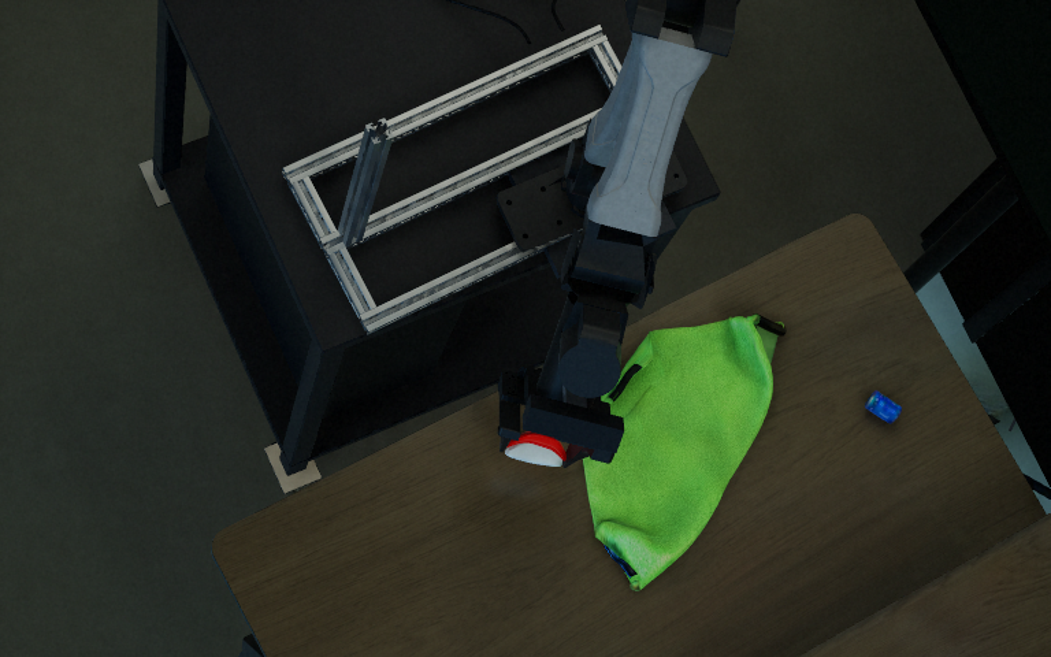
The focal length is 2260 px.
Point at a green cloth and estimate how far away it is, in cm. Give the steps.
Location: (679, 468)
Edge pixels: (604, 547), (734, 317)
Size in the image = sqrt((734 - 604)^2 + (547 - 317)^2) = 264 px
True size: about 27.9 cm
Depth = focal length * true size / size in the image = 2260 * 27.9 / 264 = 238.8 cm
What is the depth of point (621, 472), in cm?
232.2
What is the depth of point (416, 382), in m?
2.912
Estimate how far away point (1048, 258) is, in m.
2.709
